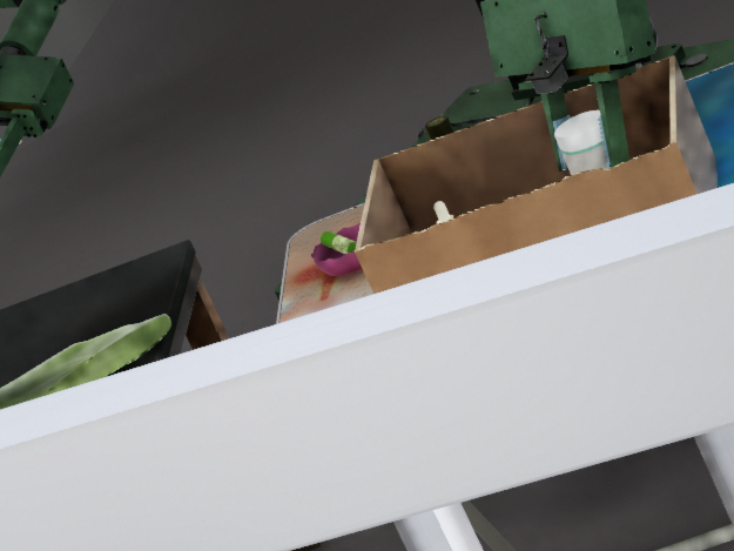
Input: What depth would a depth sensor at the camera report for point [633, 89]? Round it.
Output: In camera coordinates, point [633, 89] has a depth of 10 ft.
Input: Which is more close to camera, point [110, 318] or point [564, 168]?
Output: From the camera's viewpoint, the closer of point [110, 318] and point [564, 168] is point [564, 168].
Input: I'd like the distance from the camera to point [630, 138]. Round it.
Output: From where the picture was taken, point [630, 138] is about 10 ft away.
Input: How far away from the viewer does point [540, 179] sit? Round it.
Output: The estimated depth of point [540, 179] from the camera is 10 ft.
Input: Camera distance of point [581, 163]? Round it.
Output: The camera's distance to point [581, 163] comes out to 9 ft.
